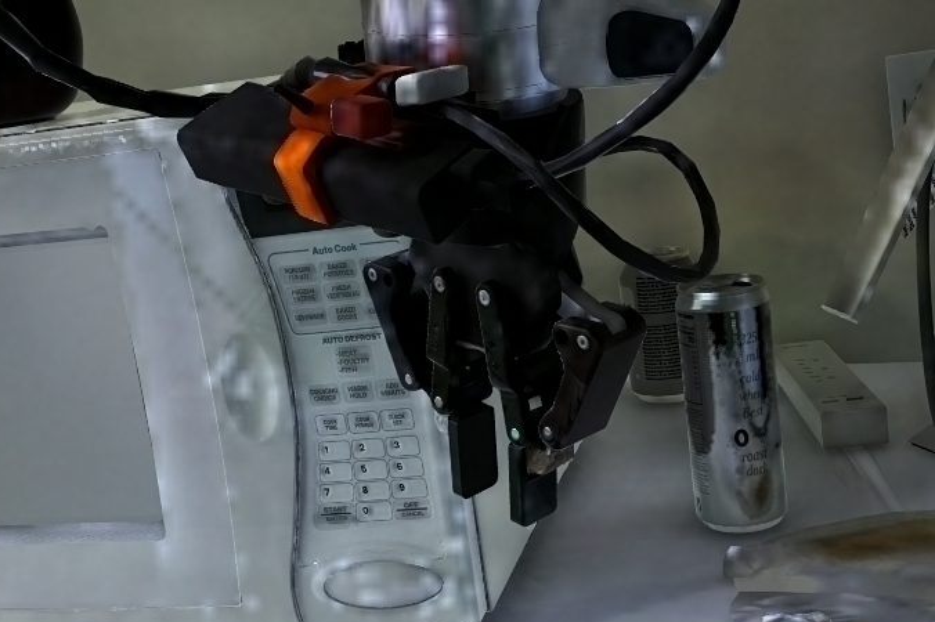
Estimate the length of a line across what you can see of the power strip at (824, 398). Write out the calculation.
Actual size ≈ 5.1 cm
Endpoints: (800, 415), (857, 376)
Apparent size = √((857 - 800)² + (415 - 376)²) = 69 px
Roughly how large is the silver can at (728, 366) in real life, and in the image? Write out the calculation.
Actual size ≈ 16.1 cm
Endpoints: (719, 273), (745, 531)
Apparent size = √((745 - 719)² + (531 - 273)²) = 259 px
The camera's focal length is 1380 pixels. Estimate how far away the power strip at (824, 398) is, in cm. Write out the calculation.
Distance from the camera = focal length × actual size / apparent size = 1380 × 5.1 / 69 = 102.0 cm
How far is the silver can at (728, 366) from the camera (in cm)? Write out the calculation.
Distance from the camera = focal length × actual size / apparent size = 1380 × 16.1 / 259 = 85.8 cm
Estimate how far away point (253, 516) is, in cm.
74.6
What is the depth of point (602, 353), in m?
0.50
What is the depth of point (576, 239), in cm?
126.6
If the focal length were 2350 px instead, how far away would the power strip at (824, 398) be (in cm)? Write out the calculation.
Distance from the camera = focal length × actual size / apparent size = 2350 × 5.1 / 69 = 173.7 cm
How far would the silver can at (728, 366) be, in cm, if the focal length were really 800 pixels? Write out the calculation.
Distance from the camera = focal length × actual size / apparent size = 800 × 16.1 / 259 = 49.7 cm
